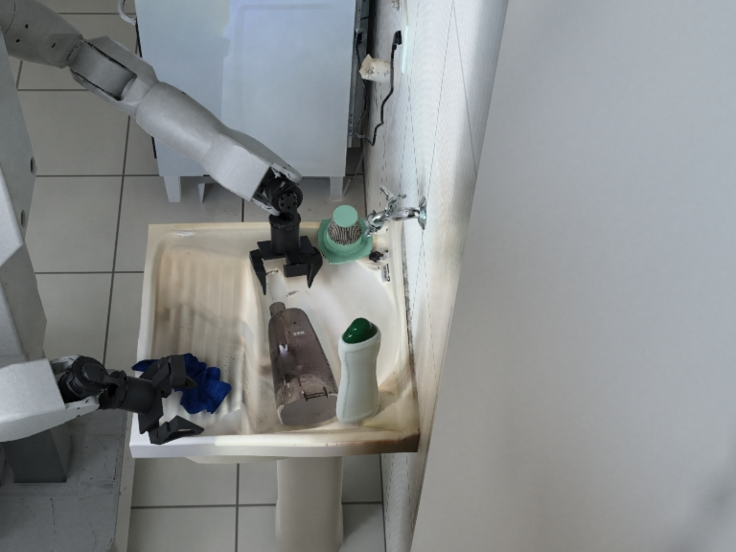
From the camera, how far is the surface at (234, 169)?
About 2.26 m.
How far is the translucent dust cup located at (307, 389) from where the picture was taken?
About 2.32 m.
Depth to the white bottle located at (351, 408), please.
About 2.14 m.
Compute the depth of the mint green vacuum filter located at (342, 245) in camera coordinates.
About 2.38 m.
